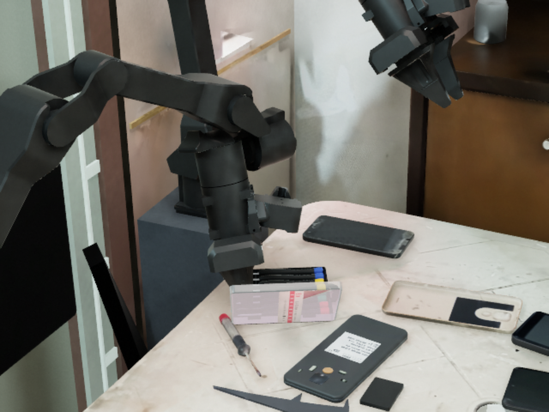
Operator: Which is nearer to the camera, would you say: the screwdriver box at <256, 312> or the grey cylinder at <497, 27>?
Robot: The screwdriver box
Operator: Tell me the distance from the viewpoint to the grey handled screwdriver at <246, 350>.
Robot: 1.28 m
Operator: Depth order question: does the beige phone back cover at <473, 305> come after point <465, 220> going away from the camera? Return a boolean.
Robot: False
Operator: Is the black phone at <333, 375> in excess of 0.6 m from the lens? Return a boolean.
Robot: True
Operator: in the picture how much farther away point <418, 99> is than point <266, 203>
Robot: 0.30 m
